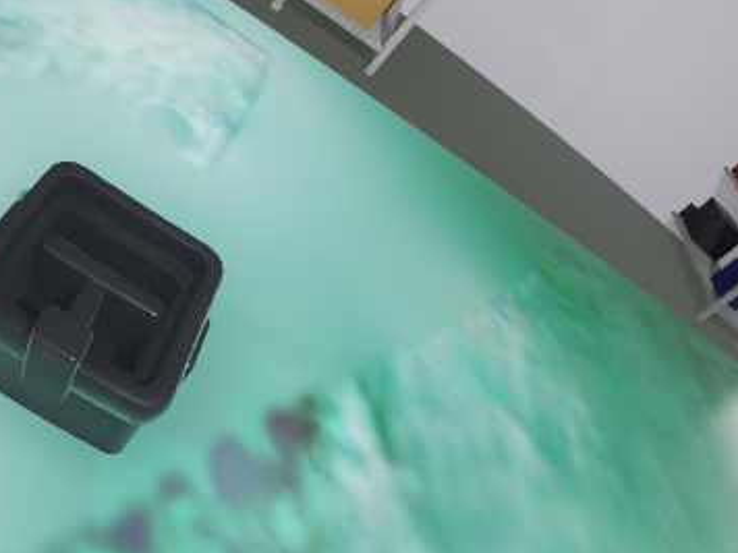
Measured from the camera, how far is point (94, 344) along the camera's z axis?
7.9 centimetres

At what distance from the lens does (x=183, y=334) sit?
0.235 feet

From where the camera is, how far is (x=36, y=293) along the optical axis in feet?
0.25

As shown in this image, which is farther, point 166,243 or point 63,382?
point 166,243

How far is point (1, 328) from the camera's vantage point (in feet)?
0.19

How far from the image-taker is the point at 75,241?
0.08 metres

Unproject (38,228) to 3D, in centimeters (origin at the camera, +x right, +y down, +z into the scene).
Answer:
(-4.5, -0.5, 7.0)

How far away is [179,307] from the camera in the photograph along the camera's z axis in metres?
0.08

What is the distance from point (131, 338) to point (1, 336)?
0.071 feet

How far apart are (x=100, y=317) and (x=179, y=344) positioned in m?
0.01

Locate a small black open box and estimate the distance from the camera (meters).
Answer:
(42, 328), 0.056 meters

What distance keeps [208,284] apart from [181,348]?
0.01 meters

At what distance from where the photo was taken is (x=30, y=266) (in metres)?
0.07

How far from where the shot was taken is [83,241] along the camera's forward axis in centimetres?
7.8

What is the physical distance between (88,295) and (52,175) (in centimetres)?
1.8

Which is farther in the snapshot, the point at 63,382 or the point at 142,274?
the point at 142,274

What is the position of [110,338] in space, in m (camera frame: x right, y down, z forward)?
(-0.038, 0.010, 0.079)
